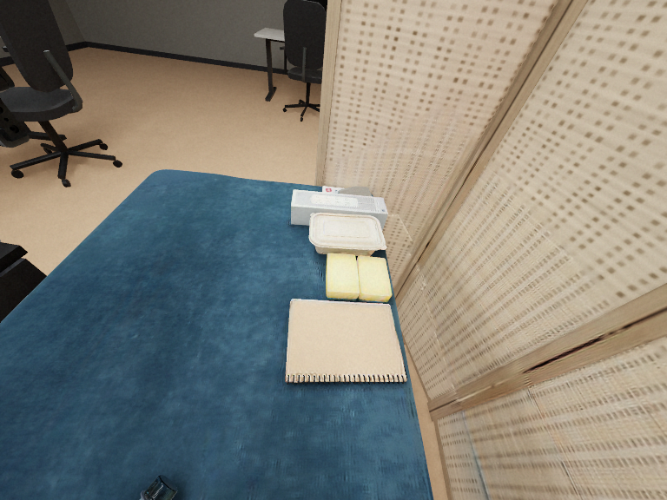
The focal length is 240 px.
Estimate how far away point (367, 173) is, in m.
0.81
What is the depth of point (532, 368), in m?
0.60
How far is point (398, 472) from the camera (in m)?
0.34
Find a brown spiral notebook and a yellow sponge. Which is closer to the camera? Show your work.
Brown spiral notebook: at (313, 353), depth ≈ 42.5 cm
Yellow sponge: at (380, 292), depth ≈ 50.8 cm
Depths: 42.5 < 50.8
Closer: brown spiral notebook
